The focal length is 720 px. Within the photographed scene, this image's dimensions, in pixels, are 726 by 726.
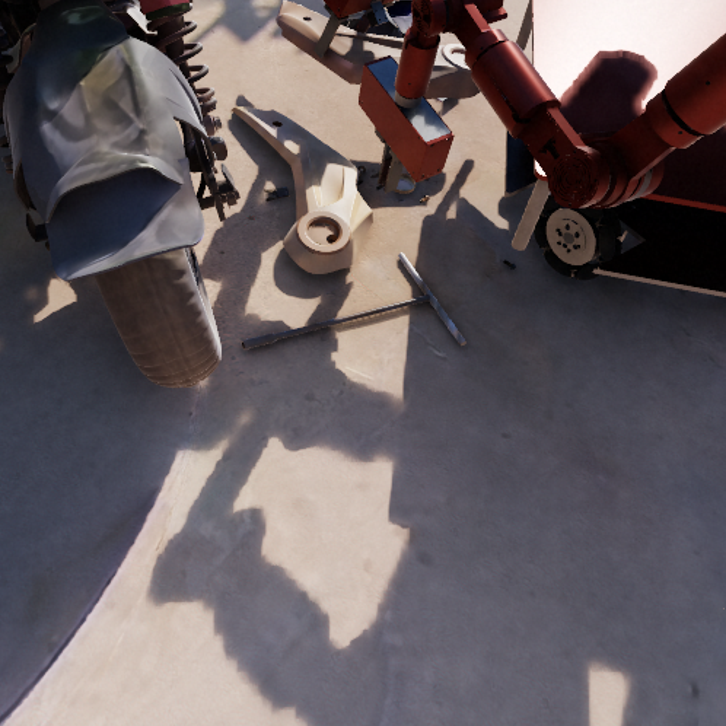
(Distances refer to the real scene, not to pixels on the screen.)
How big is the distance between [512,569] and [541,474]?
137mm

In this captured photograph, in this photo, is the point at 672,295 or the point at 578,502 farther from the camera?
the point at 672,295

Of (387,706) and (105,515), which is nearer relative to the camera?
(387,706)

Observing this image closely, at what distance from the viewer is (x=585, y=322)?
1122 millimetres

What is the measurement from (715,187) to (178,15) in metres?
0.668

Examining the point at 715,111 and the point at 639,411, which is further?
the point at 639,411

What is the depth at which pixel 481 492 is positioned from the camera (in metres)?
0.918

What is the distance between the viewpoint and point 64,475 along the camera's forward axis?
0.842m

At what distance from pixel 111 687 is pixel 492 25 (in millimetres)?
1496

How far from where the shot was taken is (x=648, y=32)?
1.132 m

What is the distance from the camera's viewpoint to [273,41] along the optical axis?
57.67 inches

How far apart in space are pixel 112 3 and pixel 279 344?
0.499m

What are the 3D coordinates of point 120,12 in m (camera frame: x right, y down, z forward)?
(-0.268, -0.389, 0.758)

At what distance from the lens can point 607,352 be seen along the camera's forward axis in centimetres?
109.5

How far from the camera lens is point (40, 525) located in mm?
804

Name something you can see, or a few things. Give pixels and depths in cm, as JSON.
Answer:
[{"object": "beige side panel", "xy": [349, 222], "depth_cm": 111.0}]

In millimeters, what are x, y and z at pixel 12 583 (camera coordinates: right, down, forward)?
(-381, 240, 763)

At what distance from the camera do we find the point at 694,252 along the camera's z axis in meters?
1.045
